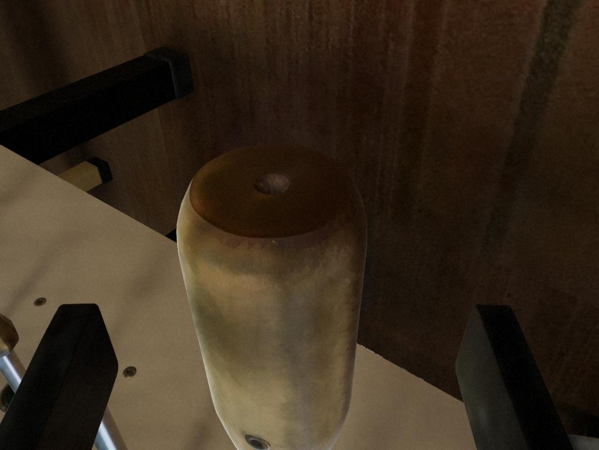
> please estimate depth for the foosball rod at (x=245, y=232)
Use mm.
79 millimetres
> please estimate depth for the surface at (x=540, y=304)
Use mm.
1061 millimetres
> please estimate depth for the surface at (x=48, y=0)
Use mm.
1586 millimetres
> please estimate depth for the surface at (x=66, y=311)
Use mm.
96 millimetres
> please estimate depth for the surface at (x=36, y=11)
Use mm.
1661 millimetres
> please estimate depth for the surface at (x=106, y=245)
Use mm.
687 millimetres
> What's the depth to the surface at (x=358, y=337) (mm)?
1528 millimetres
